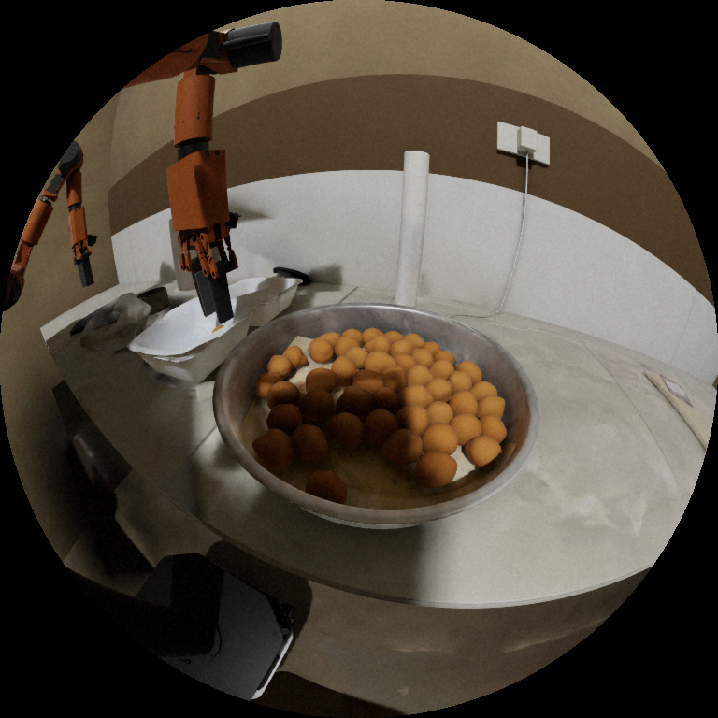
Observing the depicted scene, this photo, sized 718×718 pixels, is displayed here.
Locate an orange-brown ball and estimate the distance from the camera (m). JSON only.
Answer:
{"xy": [444, 468], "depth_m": 0.141}

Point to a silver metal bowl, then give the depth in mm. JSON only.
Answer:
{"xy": [277, 340], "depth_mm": 263}

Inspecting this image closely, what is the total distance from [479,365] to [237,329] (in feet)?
0.953

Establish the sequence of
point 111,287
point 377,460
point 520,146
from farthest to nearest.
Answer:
point 111,287
point 520,146
point 377,460

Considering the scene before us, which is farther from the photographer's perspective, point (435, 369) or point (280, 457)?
point (435, 369)

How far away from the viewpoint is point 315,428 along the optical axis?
6.62 inches

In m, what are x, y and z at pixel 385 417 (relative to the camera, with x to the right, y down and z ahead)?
(0.020, 0.043, 0.179)

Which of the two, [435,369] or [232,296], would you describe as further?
[232,296]

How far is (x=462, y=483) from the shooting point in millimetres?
155

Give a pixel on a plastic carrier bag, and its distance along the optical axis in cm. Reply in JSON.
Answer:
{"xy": [113, 334], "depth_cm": 26.6}

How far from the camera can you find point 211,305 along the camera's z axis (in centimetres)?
28.8

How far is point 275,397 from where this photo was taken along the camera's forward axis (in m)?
0.196

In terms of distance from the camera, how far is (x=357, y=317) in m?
0.316

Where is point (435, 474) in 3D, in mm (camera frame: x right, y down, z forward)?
(48, 73, 140)

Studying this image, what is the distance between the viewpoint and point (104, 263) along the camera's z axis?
72.4 centimetres

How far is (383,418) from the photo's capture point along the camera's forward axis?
0.584 ft

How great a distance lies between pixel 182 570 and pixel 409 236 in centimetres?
107.7

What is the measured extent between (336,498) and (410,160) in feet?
1.535

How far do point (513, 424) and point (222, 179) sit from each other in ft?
1.160

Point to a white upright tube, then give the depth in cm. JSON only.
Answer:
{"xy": [410, 272], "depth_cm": 42.5}

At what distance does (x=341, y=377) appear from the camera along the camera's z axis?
23.5 centimetres
